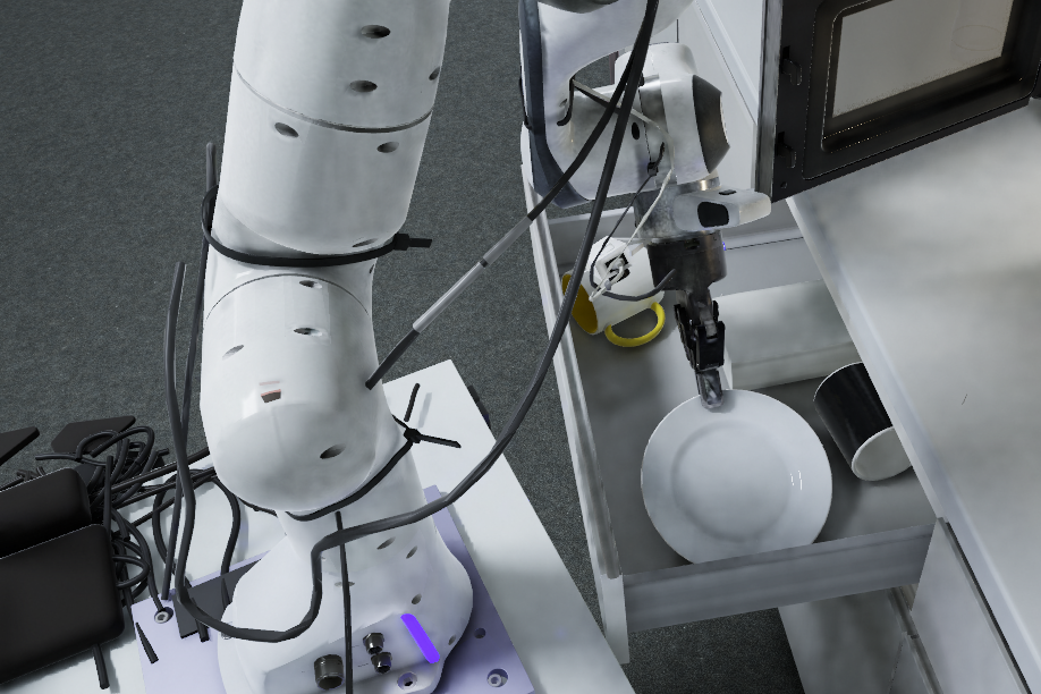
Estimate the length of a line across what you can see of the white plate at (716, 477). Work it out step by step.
True span: about 18.8 cm
Opposite edges: (642, 488), (827, 457)
Span in pixels = sqrt((827 - 642)^2 + (488 - 457)^2) = 188 px
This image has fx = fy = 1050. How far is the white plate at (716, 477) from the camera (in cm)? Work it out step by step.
Distance from the camera = focal length * true span / span in pixels = 1050 * 18.8 / 188 = 105.0 cm
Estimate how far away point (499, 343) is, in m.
2.276
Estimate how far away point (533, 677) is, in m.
0.900
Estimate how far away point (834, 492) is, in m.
1.074
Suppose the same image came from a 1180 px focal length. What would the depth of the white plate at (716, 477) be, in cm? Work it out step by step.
Distance from the camera = focal length * true span / span in pixels = 1180 * 18.8 / 188 = 118.0 cm
